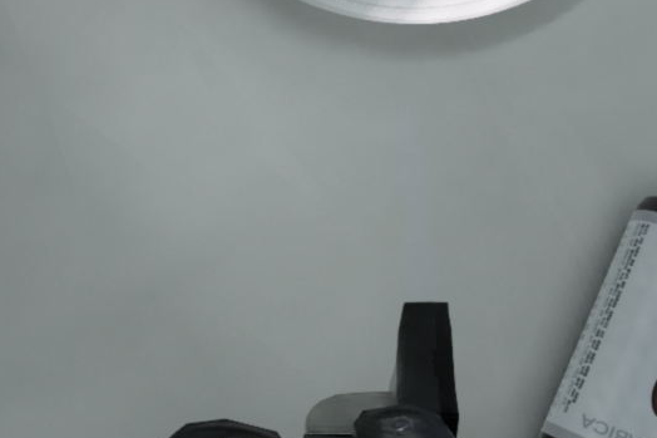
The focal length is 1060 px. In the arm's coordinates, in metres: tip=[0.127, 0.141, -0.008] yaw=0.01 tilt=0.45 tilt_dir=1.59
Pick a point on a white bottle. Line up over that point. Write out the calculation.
White bottle: at (618, 393)
Where the gripper would land: (513, 358)
Gap right in the picture ~ 0.020 m
Gap up in the picture ~ -0.006 m
Picture right, in the arm's axes = (cos(yaw), sin(yaw)) = (cos(0.01), sin(0.01)) = (1.000, 0.010)
Picture up, in the arm's axes = (-sin(yaw), cos(yaw)) = (-0.010, 1.000)
Move = gap right * picture right + gap up * picture up = 0.020 * (1.000, 0.010) + (-0.006) * (-0.010, 1.000) = (0.020, -0.006) m
New position = tip + move = (0.127, 0.141) + (0.020, -0.006) = (0.147, 0.135) m
Length of the move = sqrt(0.020**2 + (-0.006)**2) = 0.021 m
Lined up before the move (within 0.02 m)? 0.021 >= 0.02, so no
